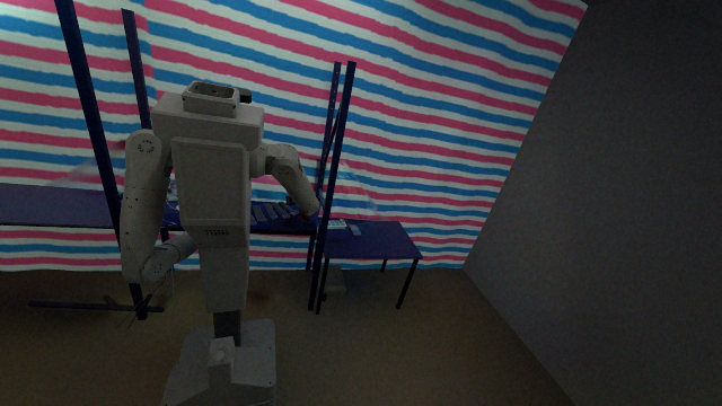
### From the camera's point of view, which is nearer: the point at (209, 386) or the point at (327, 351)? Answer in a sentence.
The point at (209, 386) is closer.

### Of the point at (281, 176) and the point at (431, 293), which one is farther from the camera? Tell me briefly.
Farther: the point at (431, 293)

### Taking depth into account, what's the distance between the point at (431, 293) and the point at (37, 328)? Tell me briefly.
Best guess: 9.6 feet.

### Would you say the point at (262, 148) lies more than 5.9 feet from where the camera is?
nope

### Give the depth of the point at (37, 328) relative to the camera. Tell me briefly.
Maybe 5.1 feet.

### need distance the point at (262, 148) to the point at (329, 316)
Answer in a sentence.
My estimate is 5.3 feet.

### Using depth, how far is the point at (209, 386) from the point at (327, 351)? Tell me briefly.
Approximately 2.9 feet.

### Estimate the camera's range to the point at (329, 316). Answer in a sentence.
It's roughly 6.8 feet from the lens.

